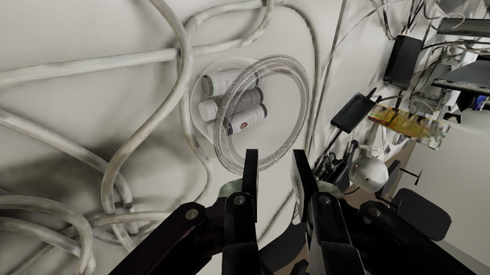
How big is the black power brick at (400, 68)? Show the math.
Actual size ≈ 14.3 cm
Opposite edges: (394, 88), (410, 36)
Size in pixels = √((410 − 394)² + (88 − 36)²) = 54 px
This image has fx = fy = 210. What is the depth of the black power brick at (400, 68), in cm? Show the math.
Distance = focal length × actual size ÷ size in pixels = 210 × 14.3 ÷ 54 = 55.6 cm
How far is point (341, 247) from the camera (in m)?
0.067
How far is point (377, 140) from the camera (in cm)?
73.9
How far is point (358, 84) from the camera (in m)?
0.485
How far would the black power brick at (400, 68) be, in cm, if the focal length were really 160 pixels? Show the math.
Distance = focal length × actual size ÷ size in pixels = 160 × 14.3 ÷ 54 = 42.4 cm
